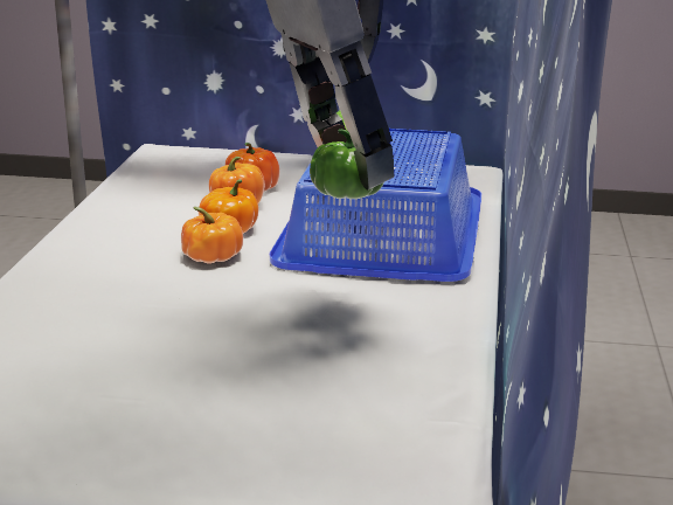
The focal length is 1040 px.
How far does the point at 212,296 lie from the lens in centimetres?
126.6

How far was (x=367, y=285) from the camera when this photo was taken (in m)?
1.30

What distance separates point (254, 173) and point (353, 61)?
47.5cm

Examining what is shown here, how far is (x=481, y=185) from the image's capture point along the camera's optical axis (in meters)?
1.65

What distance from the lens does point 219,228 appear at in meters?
1.33

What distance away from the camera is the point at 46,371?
3.603 feet

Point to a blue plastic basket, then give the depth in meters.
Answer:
[448,202], 1.302 meters

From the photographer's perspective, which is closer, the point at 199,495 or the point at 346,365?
the point at 199,495

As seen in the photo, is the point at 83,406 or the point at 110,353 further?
the point at 110,353

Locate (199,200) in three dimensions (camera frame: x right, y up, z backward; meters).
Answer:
(-0.206, 0.078, -1.568)

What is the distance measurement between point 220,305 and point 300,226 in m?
0.16

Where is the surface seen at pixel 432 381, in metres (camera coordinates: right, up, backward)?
(0.101, -0.135, -1.082)

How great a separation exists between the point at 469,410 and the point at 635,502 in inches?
47.96

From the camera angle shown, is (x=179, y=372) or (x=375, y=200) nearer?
(x=179, y=372)

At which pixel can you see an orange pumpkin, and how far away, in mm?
(201, 236), 1329 mm

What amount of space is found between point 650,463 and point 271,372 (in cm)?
138.6

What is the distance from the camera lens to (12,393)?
1.06 m

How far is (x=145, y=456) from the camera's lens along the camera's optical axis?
957mm

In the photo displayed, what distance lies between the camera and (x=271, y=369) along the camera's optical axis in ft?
3.62
